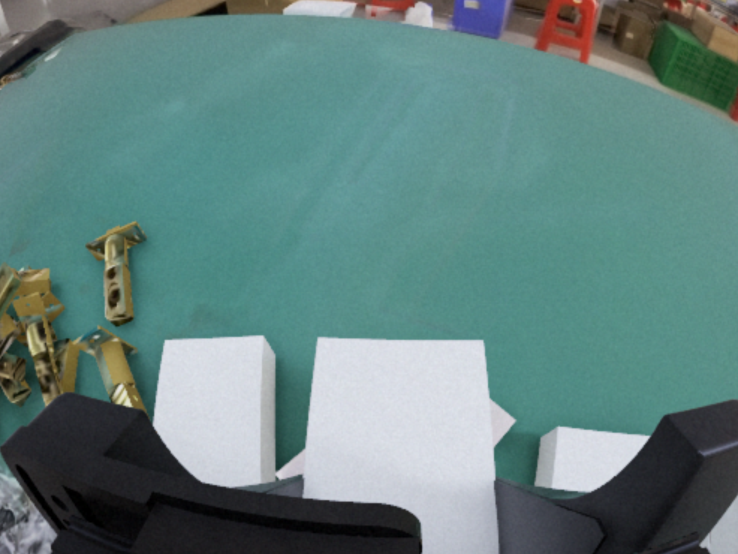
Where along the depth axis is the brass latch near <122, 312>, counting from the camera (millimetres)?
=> 246
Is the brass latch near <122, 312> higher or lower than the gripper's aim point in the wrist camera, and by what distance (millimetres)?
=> up by 15
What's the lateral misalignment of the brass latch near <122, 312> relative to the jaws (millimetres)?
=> left by 212
